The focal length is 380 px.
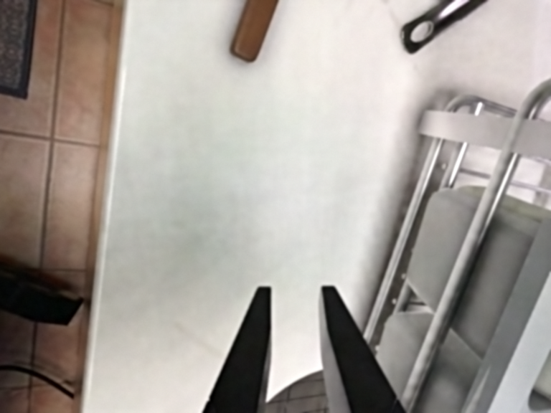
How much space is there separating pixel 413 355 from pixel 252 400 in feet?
0.549

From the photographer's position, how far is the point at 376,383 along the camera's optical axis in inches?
3.29

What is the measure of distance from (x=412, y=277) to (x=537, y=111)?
11.4 cm

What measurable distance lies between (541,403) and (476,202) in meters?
0.094

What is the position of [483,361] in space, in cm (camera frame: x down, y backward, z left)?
(6.4, -15.8, -8.6)

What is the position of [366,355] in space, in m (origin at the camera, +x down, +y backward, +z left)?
(0.035, -0.089, -0.021)

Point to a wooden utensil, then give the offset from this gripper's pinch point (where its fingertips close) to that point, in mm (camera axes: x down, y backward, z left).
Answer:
(256,21), offset (-113, -68, 15)

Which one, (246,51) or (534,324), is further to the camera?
(246,51)

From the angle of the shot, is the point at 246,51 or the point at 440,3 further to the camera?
the point at 440,3

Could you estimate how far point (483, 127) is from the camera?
19.2cm

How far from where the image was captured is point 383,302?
259 millimetres

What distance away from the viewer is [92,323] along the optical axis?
0.195 meters

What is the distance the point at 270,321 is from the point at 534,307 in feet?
0.351

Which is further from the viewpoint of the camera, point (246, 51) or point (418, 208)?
point (418, 208)

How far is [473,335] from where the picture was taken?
0.590ft

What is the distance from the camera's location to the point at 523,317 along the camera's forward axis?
0.476 feet

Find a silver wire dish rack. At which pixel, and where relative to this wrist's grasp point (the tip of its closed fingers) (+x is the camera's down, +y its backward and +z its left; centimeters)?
[536, 131], offset (-5.7, -4.8, -10.3)

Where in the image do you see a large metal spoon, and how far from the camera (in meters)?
[451, 16], 0.234 meters

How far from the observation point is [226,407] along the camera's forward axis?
80mm

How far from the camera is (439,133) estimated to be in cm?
22.6
